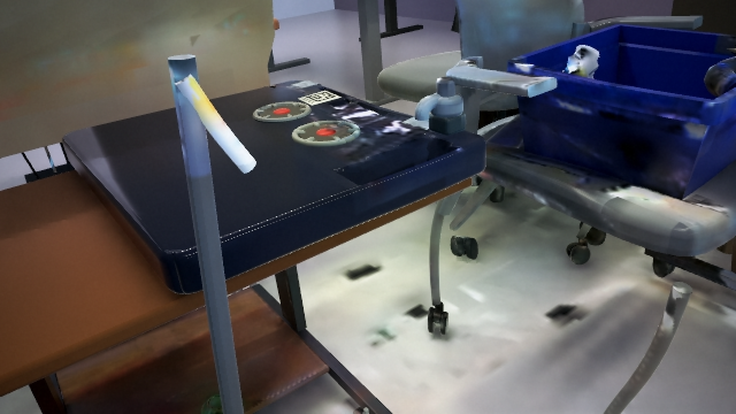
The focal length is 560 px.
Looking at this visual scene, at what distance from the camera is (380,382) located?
122.2 centimetres

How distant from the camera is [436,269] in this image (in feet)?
4.199

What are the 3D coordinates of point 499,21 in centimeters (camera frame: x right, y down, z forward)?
(25.5, -36.0, 107.8)

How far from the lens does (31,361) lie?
1.450 feet

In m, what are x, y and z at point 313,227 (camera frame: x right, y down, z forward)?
(-0.053, 0.020, 0.543)

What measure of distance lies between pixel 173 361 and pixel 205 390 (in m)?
0.135

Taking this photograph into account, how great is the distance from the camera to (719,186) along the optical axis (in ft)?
2.772

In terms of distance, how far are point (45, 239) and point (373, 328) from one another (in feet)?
2.915

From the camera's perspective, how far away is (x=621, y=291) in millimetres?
1435

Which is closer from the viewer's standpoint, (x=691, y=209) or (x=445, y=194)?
(x=445, y=194)

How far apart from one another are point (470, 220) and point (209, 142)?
1.242m

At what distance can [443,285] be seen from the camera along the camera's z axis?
4.987 ft

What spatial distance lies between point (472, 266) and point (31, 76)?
1178 millimetres

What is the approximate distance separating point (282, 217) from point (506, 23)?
0.767 meters

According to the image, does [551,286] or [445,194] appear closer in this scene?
[445,194]

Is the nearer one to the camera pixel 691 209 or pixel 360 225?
pixel 360 225

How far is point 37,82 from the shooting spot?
0.772 metres

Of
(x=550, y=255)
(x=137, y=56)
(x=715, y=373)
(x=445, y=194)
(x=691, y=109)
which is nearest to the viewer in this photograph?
(x=445, y=194)

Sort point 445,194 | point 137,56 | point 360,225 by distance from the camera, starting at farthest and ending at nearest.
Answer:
point 137,56, point 445,194, point 360,225

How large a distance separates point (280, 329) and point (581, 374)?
2.228 ft

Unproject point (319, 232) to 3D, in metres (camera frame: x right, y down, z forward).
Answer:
(-0.048, 0.026, 0.549)

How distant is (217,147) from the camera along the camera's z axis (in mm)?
698

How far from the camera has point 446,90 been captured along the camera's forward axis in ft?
2.172
